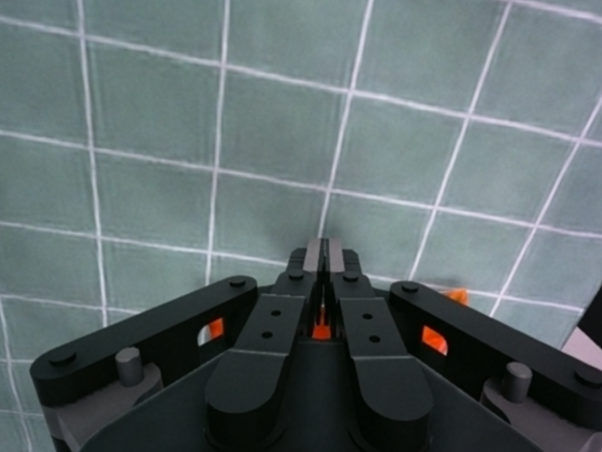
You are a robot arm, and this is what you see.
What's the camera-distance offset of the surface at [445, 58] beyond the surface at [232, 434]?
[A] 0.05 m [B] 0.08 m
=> B
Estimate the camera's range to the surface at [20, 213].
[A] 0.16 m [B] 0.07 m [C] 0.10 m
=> A
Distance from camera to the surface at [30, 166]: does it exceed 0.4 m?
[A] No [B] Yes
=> A
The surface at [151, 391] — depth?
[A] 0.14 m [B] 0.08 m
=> B
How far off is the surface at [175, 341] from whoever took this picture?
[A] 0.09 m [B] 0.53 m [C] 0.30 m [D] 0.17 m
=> A
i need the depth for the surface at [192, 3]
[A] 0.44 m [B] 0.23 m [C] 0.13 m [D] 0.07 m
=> C
